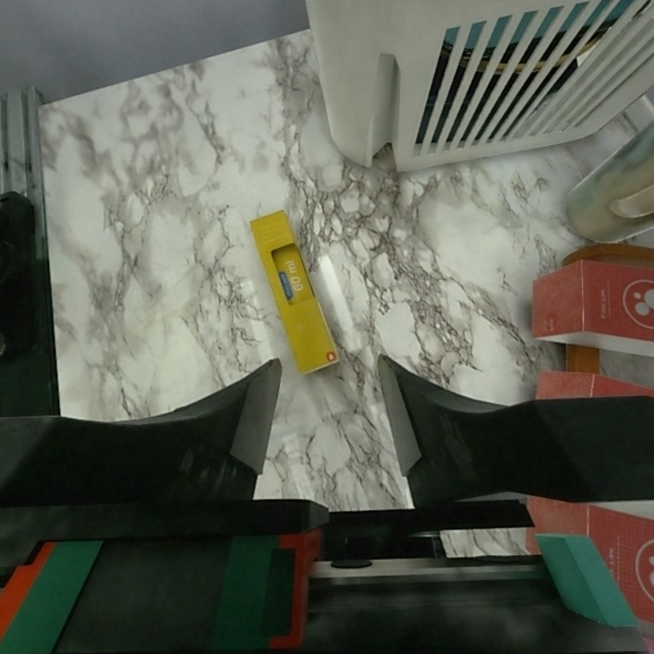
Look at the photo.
Relative to the camera, pixel (320, 627) sits at a depth of 2.4 cm.
The distance from the camera to the red toothpaste box seen at (599, 314) is 14.5 cm.
The z-distance from the camera to pixel (150, 169) is 28.9 cm.
The 3D distance between the red toothpaste box seen at (599, 314) and the white plastic basket seen at (407, 13) comes to 23.4 cm.
